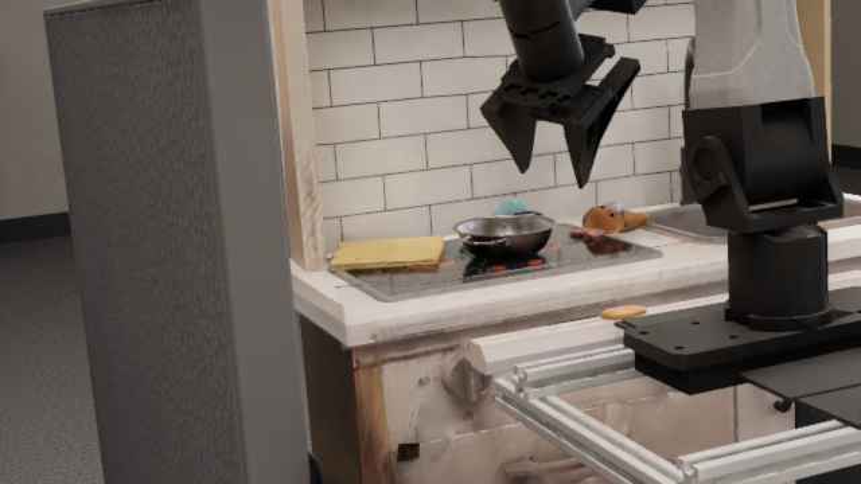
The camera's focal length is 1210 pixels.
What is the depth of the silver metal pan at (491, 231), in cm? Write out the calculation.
True span ~ 8.4 cm
Edges: (462, 243), (551, 229)
Apparent span = sqrt((551 - 462)**2 + (243 - 229)**2) = 90 px
Depth = focal length * true span / apparent span = 1210 * 8.4 / 90 = 112.9 cm
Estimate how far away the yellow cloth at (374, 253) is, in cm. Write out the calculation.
True span ~ 10.7 cm
Edges: (332, 257), (443, 249)
Apparent span = sqrt((443 - 332)**2 + (257 - 249)**2) = 111 px
Depth = focal length * true span / apparent span = 1210 * 10.7 / 111 = 116.6 cm
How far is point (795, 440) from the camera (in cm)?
64.8
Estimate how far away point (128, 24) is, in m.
0.994
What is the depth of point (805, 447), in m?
0.644
